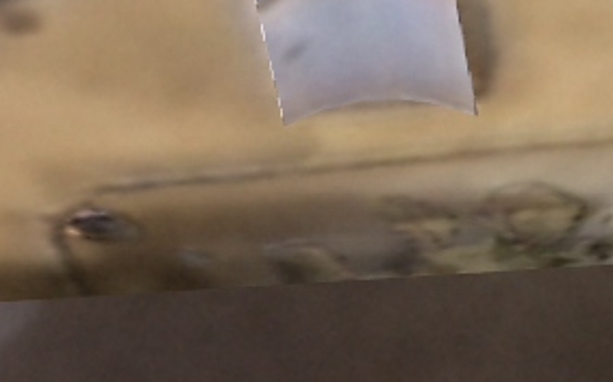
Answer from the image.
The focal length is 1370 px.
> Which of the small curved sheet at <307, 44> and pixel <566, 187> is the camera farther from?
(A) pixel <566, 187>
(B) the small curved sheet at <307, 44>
(A)
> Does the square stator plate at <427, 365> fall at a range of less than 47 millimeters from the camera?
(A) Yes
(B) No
(B)
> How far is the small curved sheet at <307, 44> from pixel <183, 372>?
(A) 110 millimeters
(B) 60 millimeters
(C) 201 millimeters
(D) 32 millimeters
(D)
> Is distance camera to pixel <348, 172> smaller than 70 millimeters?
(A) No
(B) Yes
(A)
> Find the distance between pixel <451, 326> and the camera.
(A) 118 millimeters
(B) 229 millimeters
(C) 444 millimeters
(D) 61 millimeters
(A)
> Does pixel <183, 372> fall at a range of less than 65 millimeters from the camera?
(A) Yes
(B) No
(B)
